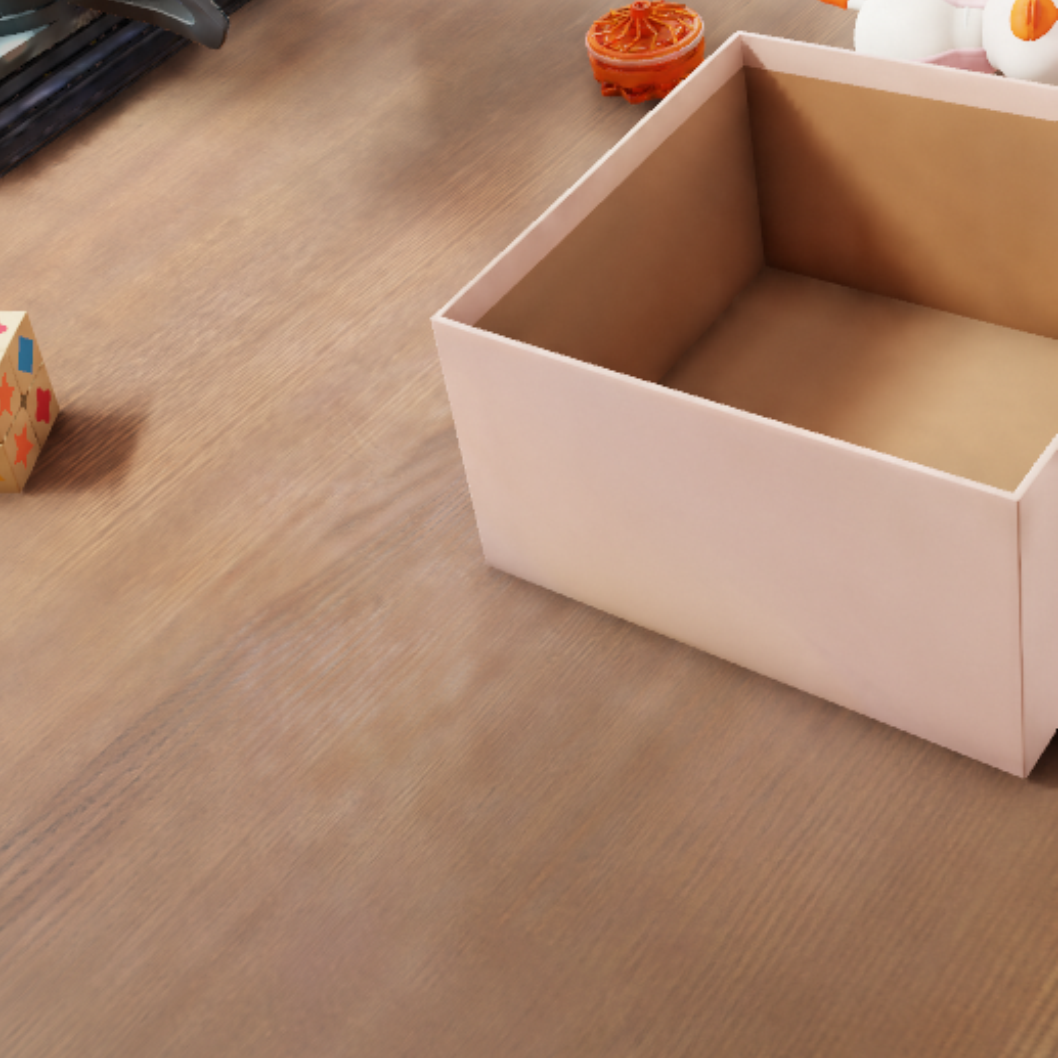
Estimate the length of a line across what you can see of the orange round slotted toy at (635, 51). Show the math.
Real size ≈ 5.1 cm
Opposite edges: (589, 63), (703, 36)
Size in pixels = √((703 - 589)² + (63 - 36)²) = 117 px
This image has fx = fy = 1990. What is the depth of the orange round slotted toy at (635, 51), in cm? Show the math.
Distance from the camera = focal length × real size / size in pixels = 1990 × 5.1 / 117 = 86.7 cm
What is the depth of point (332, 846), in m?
0.58
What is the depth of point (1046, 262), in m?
0.67
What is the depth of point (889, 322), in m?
0.72
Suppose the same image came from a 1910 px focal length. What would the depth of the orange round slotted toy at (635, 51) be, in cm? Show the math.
Distance from the camera = focal length × real size / size in pixels = 1910 × 5.1 / 117 = 83.3 cm
